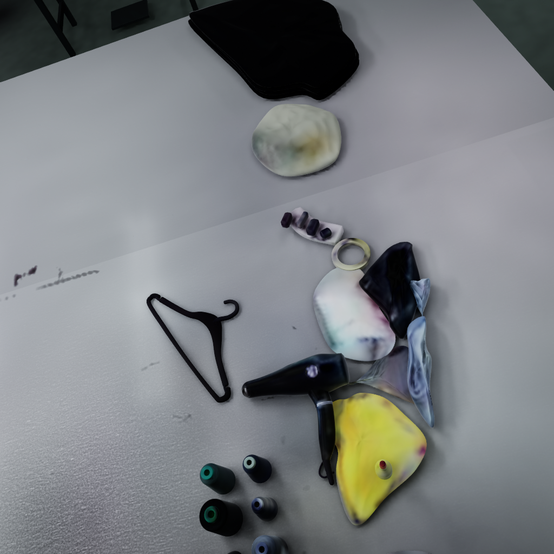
<question>Need depth of the black plastic clothes hanger @ (205,319) from the camera. Measure in meters. A rough figure will do.</question>
<answer>1.3</answer>
<question>Could you estimate how far the black tapered cylinder @ (211,521) is from the camera (meters)? A rough figure will do.</question>
<answer>0.9</answer>
<question>Can you tell me whether the surface at (135,377) or the surface at (34,207) is closer to the camera?</question>
<answer>surface at (135,377)</answer>
<question>Between the surface at (182,525) and the surface at (16,133), which is nearer the lens?</question>
<answer>surface at (182,525)</answer>
<question>Find the distance between the black tapered cylinder @ (211,521) and the surface at (135,377). Measure in meters. A rough figure will do.</question>
<answer>0.5</answer>
